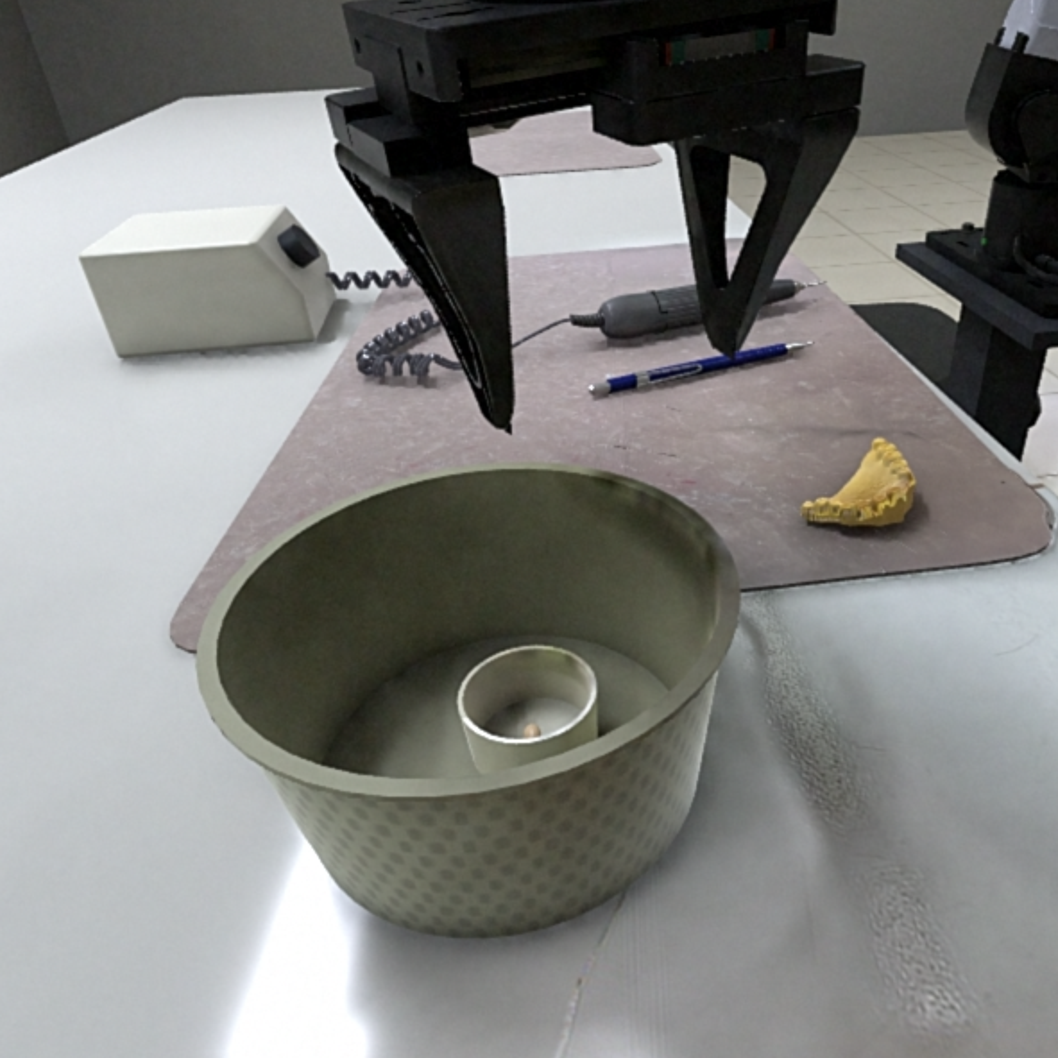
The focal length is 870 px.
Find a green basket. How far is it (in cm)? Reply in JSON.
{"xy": [351, 765], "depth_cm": 28.8}
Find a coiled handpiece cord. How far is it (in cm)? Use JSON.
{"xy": [380, 344], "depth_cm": 59.9}
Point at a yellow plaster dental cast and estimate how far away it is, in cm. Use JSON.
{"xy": [874, 487], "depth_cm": 40.9}
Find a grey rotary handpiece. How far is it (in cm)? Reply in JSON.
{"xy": [631, 314], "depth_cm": 58.9}
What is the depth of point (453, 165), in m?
0.188
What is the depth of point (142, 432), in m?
0.516
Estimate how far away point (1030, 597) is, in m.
0.355
